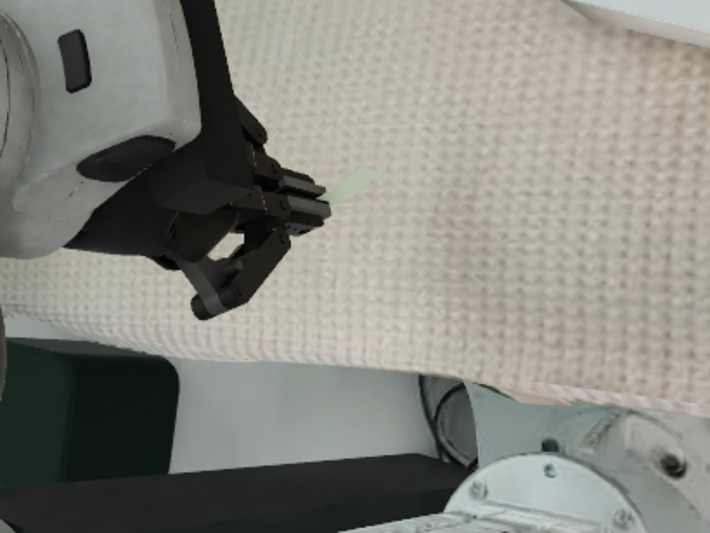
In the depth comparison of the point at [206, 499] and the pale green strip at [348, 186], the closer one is the pale green strip at [348, 186].
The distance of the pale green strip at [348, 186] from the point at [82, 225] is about one hundred seventy-seven millimetres.
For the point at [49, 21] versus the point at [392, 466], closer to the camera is the point at [49, 21].
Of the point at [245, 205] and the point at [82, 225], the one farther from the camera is the point at [245, 205].
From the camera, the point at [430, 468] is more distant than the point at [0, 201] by nine hundred fifty-two millimetres.
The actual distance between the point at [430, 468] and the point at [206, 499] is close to four hundred fifteen millimetres.
